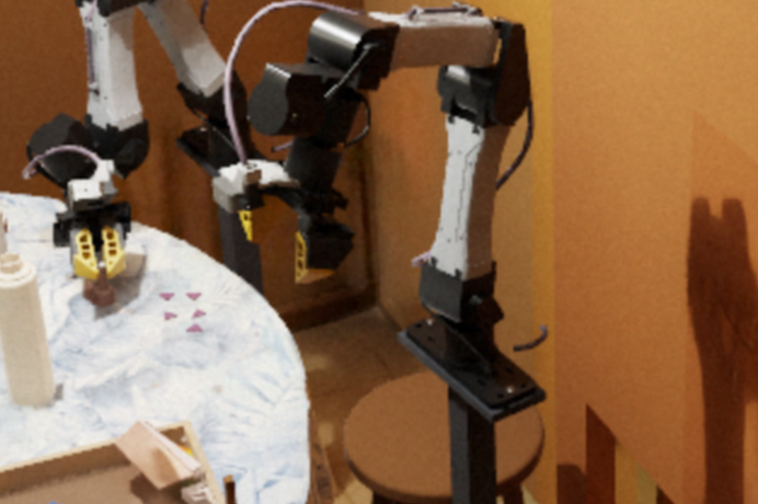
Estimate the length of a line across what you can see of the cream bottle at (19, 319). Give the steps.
Actual size ≈ 19.7 cm
Edge pixels: (8, 252), (34, 404)
Size in the image = √((34 − 8)² + (404 − 252)²) = 154 px
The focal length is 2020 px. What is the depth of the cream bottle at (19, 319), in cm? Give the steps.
Depth = focal length × actual size ÷ size in the image = 2020 × 19.7 ÷ 154 = 258.4 cm
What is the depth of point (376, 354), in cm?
381.7
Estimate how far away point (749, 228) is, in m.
2.402
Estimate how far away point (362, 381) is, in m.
3.745
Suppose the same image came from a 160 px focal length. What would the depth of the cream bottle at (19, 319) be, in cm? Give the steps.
Depth = focal length × actual size ÷ size in the image = 160 × 19.7 ÷ 154 = 20.5 cm
